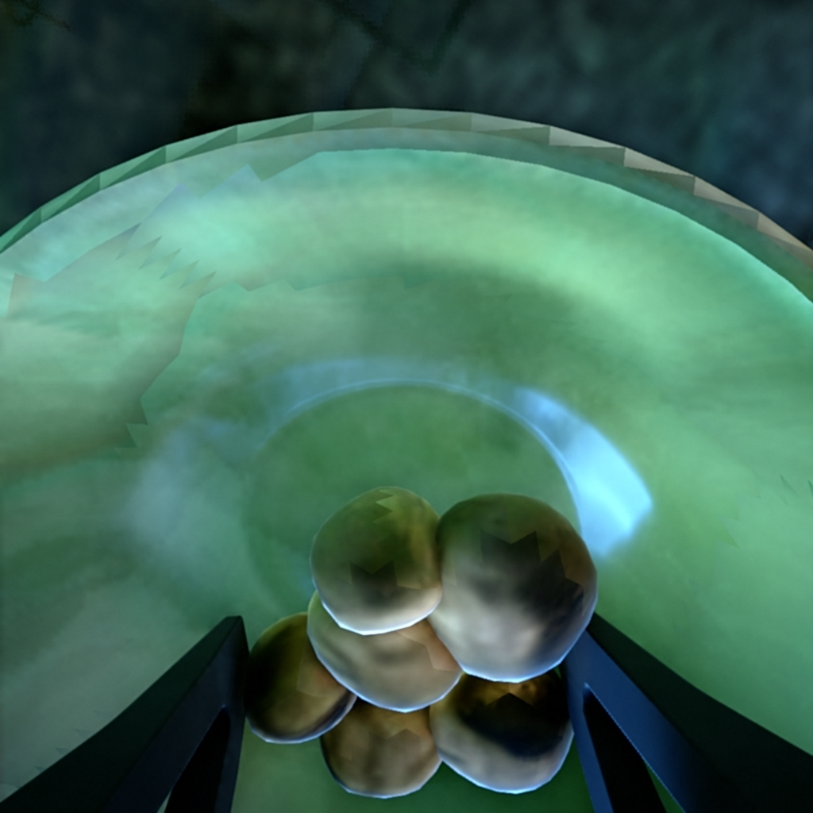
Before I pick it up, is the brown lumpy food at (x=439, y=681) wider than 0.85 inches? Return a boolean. true
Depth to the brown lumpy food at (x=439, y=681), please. Its depth is about 89 millimeters.
